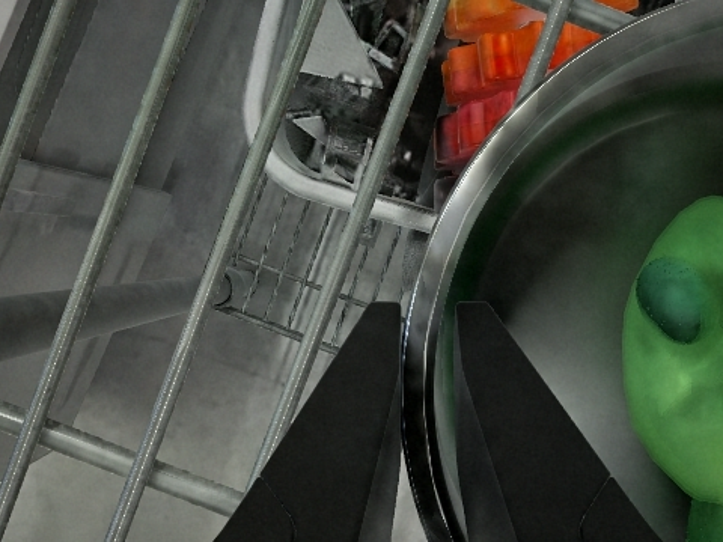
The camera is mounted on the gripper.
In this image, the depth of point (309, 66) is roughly 60.2 cm.
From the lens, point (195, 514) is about 89.3 cm away.
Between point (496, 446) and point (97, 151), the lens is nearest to point (496, 446).
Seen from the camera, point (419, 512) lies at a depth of 10.5 cm.
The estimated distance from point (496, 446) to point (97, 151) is 57.3 cm.
